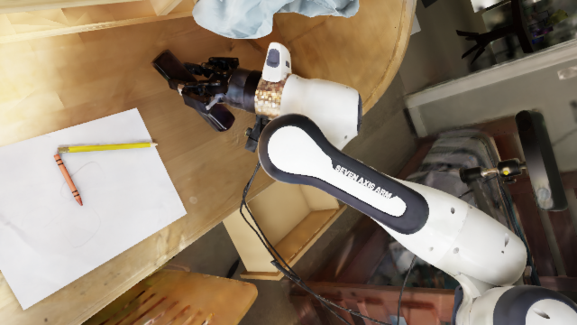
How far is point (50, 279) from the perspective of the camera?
0.51m

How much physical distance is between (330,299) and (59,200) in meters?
1.33

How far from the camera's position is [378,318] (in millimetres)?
1479

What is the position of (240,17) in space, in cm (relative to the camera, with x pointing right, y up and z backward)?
(-5.0, 15.1, -37.7)

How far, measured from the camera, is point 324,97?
57.3 cm

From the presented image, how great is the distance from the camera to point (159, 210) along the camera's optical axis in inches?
25.53

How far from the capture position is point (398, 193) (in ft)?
1.60

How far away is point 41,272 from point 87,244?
0.222ft

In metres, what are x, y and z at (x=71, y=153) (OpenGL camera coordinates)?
(-0.340, 0.015, -0.565)

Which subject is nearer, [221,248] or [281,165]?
[281,165]

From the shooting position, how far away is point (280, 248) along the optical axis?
1.01 m

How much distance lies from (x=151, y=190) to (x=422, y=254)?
1.531ft

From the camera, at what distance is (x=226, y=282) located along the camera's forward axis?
795mm

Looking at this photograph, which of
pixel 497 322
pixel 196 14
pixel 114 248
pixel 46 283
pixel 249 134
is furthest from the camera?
pixel 249 134

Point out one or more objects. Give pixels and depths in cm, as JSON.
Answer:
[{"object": "yellow pencil", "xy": [105, 148], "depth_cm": 59.5}, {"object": "white paper sheet", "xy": [120, 213], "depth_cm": 60.0}, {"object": "red crayon", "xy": [63, 168], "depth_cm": 54.5}]

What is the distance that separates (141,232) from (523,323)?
565 millimetres

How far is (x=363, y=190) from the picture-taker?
491 millimetres
